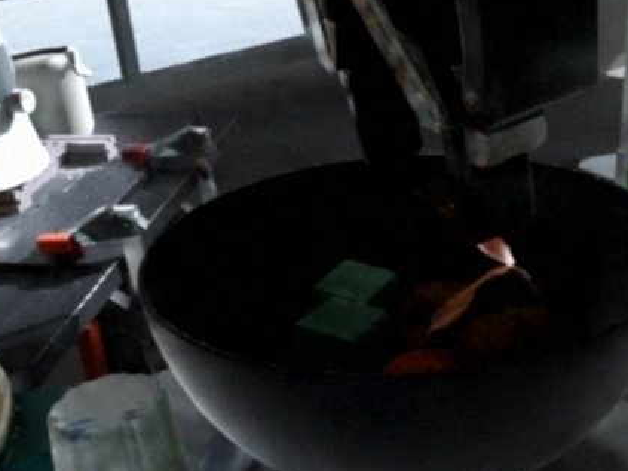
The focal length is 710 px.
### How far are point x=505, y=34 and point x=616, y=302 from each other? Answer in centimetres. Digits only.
13.5

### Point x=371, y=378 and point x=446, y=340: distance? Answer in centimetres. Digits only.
10.7

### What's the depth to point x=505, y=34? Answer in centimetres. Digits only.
15.3

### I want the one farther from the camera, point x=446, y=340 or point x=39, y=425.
point x=446, y=340

